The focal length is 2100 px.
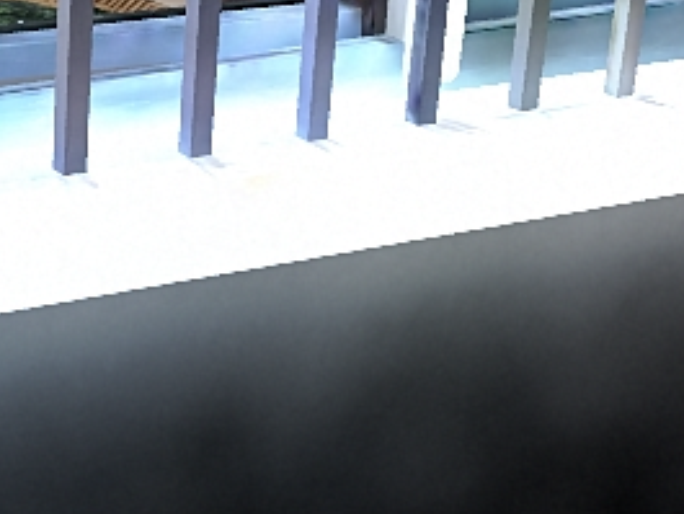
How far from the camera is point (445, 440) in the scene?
187.7cm

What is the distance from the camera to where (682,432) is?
207.3cm

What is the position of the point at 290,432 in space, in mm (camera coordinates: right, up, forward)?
(-43, -147, 1762)

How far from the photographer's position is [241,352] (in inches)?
66.95

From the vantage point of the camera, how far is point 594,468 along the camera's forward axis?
6.602 ft

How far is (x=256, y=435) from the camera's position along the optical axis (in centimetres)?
174.0

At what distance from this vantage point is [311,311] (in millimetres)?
1731

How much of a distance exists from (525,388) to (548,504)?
13.7 cm

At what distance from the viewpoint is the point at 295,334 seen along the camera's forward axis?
173.0 centimetres

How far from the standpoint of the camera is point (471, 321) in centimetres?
184.8

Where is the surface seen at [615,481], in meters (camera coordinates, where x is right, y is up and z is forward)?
(0.261, -0.216, 2.037)

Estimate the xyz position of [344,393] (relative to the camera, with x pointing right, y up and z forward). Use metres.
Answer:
(0.002, -0.116, 1.785)

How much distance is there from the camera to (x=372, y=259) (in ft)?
5.755
